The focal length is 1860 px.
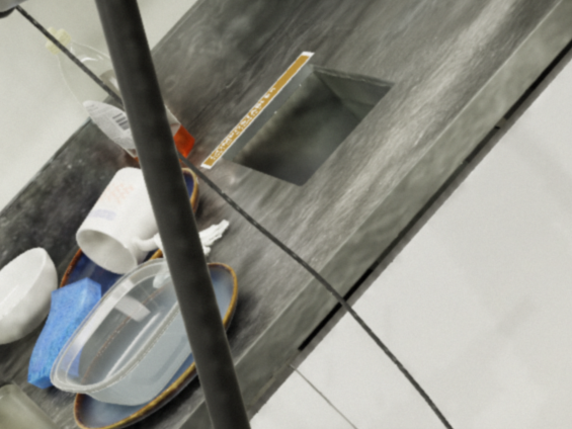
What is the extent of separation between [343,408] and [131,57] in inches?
31.20

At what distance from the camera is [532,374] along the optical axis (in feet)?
6.317

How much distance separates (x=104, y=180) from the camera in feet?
7.690

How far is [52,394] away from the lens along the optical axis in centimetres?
205.6

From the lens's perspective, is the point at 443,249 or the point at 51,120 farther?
the point at 51,120

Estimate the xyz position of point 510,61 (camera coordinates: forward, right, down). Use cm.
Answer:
(185.4, 22.3, -15.2)

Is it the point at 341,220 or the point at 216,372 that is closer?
the point at 216,372

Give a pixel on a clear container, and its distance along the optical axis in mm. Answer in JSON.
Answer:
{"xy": [146, 359], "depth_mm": 1806}

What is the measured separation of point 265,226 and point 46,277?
35.6 centimetres

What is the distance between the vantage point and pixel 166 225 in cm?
117.4

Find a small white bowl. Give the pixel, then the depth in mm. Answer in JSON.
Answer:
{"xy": [16, 310], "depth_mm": 2182}

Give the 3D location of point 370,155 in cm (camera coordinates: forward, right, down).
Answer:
(191.9, 8.6, -6.1)

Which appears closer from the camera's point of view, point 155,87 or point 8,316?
point 155,87

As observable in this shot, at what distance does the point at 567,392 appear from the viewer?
6.381ft

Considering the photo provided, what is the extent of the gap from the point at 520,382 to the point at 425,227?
0.203 metres

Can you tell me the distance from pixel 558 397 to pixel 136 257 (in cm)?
49.6

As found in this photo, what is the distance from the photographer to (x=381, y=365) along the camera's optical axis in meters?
1.858

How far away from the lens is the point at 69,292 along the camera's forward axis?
82.18 inches

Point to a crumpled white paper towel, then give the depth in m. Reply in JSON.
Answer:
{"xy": [212, 237], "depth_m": 2.031}

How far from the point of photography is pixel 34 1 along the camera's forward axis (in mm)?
2295
